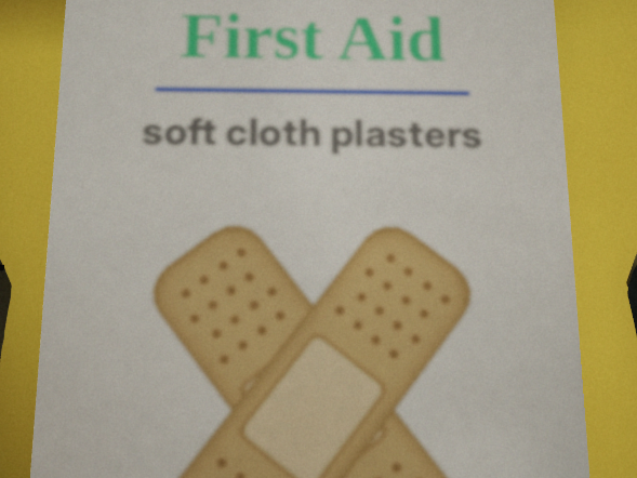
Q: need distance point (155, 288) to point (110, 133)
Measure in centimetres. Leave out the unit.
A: 2.0
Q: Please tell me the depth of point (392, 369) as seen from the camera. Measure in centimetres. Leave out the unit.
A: 8.3
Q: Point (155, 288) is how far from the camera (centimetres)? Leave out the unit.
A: 8.4
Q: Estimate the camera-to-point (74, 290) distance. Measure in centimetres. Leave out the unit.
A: 8.3
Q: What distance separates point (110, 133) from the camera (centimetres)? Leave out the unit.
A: 8.7
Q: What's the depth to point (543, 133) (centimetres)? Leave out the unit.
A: 8.9
